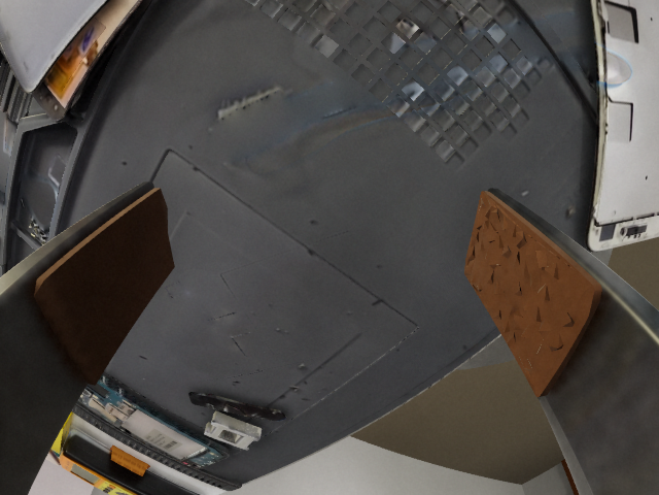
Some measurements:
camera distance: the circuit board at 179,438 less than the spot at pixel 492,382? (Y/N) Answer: Y
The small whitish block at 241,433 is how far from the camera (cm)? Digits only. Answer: 19.5
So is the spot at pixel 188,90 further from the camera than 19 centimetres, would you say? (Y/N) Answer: N
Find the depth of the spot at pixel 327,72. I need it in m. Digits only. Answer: 0.106
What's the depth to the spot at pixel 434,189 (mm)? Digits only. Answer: 125
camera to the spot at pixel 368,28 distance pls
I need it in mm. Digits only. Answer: 99
